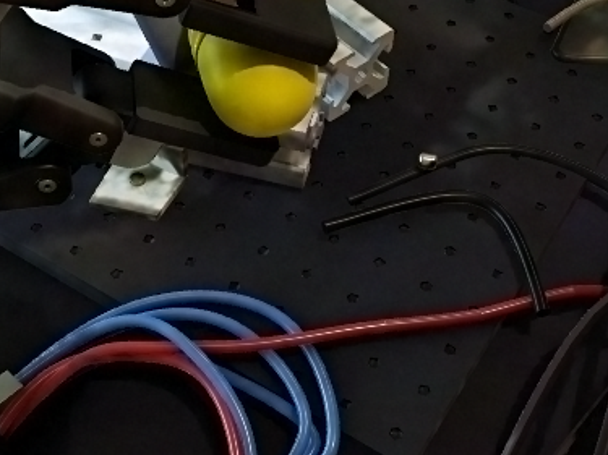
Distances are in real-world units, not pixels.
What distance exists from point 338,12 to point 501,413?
22.6 cm

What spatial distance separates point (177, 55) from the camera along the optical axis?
0.28 metres

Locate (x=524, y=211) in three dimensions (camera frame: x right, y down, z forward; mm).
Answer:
(111, -9, 572)

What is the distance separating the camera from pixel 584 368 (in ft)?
1.74

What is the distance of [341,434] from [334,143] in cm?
17.0

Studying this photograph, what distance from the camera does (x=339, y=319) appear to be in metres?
0.53

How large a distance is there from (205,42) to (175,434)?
10.74 inches

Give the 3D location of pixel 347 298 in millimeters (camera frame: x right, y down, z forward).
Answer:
(21, 34, 537)

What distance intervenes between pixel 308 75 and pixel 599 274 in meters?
0.34

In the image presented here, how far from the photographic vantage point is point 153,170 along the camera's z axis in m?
0.57

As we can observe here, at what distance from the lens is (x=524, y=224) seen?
22.30 inches

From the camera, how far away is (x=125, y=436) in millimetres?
498

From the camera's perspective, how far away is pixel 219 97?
0.849 feet

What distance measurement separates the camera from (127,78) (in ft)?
0.88

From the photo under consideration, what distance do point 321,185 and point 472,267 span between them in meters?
0.09

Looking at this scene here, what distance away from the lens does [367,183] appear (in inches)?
22.80

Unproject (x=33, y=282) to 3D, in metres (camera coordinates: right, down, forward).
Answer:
(-0.133, 0.027, 0.547)

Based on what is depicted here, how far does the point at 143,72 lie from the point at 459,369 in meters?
0.28
